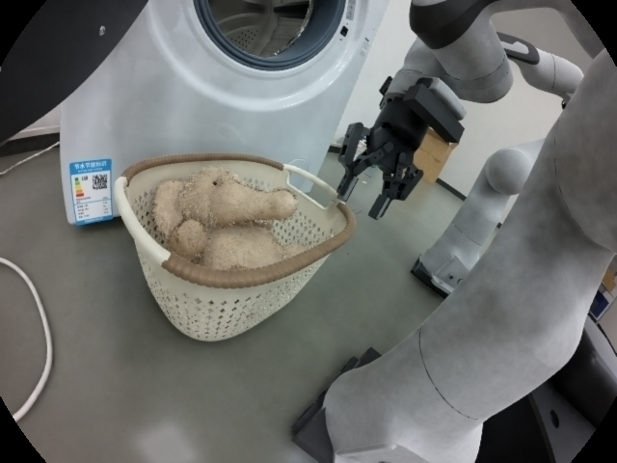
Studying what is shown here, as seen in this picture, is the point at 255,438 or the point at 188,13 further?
the point at 188,13

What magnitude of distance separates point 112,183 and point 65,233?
140mm

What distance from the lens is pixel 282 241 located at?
1.438 ft

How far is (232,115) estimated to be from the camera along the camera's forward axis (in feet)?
1.188

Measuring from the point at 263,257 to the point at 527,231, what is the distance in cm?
27.3

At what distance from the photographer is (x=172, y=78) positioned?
0.249 metres

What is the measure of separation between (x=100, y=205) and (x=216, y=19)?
60.5cm

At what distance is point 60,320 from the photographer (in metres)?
0.166

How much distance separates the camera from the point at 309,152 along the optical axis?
57.1cm

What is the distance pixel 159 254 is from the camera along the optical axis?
0.480 ft

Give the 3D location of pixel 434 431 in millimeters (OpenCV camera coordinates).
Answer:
(95, 151, 119)

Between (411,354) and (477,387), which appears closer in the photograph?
(477,387)

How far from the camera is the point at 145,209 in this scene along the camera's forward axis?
0.270m

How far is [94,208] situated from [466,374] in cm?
46.8

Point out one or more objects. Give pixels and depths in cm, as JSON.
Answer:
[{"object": "plush toy", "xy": [211, 230], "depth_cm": 29.7}]

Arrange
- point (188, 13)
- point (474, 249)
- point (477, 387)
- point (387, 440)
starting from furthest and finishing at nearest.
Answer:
point (474, 249) > point (188, 13) > point (387, 440) > point (477, 387)

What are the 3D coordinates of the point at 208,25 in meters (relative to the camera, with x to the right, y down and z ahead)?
(-0.148, -0.305, 0.243)

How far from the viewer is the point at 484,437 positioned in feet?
0.534
